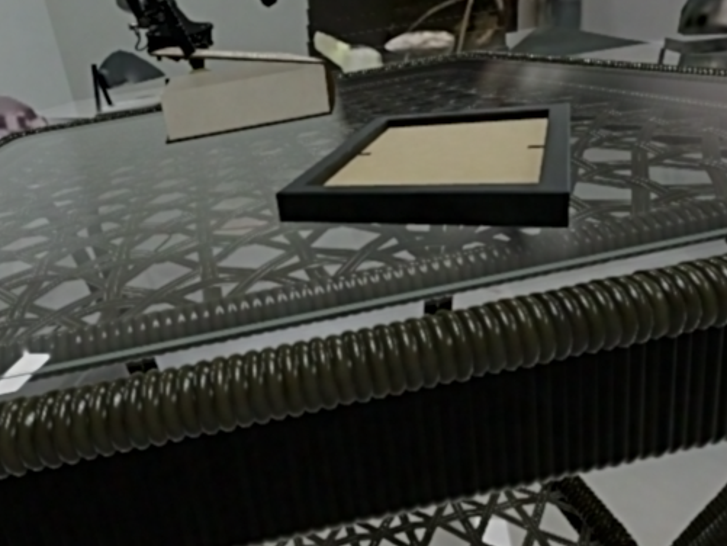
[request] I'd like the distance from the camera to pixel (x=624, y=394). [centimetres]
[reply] Around 17.5 cm.
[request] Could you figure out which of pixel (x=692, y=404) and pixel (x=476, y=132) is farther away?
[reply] Pixel (x=476, y=132).
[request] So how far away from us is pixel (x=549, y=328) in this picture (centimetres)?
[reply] Around 15.8 cm.
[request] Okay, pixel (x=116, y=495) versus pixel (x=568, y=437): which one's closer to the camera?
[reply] Pixel (x=116, y=495).
